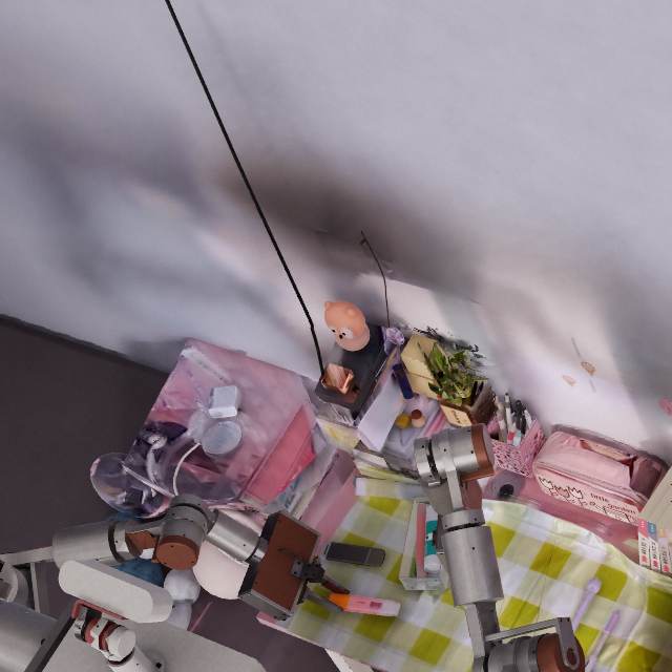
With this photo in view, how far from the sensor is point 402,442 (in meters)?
3.627

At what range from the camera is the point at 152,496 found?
3.971m

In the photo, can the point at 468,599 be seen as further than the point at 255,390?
No

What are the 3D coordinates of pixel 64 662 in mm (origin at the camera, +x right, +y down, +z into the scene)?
(-362, 435, 2975)

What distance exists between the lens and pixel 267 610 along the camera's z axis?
3543 millimetres

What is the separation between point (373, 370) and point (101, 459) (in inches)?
26.09

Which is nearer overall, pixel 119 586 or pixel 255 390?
pixel 119 586

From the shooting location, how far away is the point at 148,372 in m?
4.279

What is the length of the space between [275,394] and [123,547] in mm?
553

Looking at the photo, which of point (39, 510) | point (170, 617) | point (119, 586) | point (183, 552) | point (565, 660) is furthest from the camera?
point (39, 510)

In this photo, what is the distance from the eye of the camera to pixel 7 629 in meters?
3.100

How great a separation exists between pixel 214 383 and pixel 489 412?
594 mm

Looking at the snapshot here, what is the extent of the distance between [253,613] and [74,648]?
2.983 feet

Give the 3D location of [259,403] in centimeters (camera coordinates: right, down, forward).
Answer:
(-13.4, 12.0, 394.1)

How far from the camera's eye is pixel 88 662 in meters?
2.962

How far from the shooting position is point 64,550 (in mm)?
3526

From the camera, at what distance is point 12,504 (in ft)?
13.765
